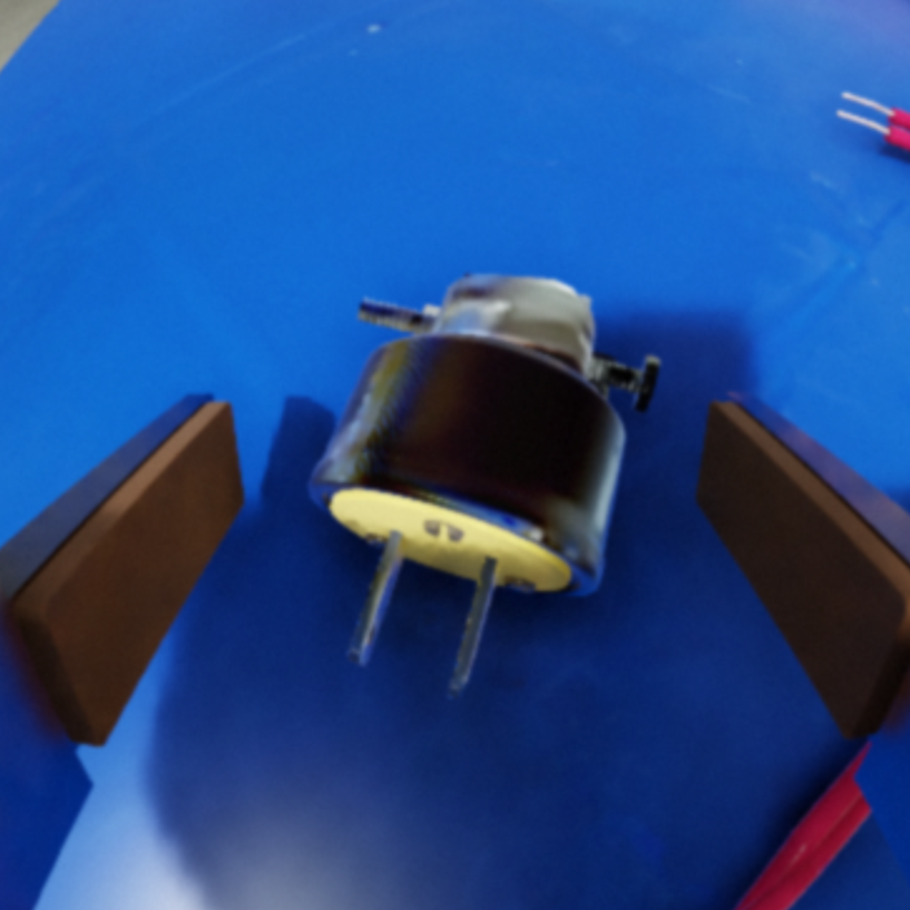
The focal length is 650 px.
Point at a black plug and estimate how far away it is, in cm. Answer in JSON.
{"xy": [461, 458], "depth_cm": 6.6}
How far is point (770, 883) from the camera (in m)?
0.07
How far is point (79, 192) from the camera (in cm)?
13.0
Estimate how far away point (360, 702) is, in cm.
9.0
